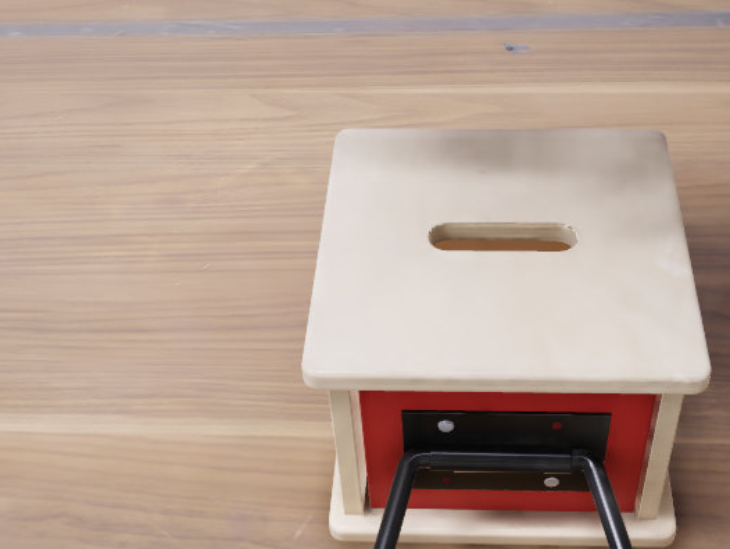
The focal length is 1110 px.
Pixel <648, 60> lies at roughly 29 inches from the camera.
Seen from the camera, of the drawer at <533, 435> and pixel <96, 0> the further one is pixel <96, 0>.
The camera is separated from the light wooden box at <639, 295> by 17 inches.
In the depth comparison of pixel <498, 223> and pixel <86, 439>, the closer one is pixel <498, 223>.
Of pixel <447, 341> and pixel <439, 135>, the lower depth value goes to pixel <447, 341>.
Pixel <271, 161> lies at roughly 27 inches from the camera.
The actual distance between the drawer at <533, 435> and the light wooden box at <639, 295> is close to 3 inches.
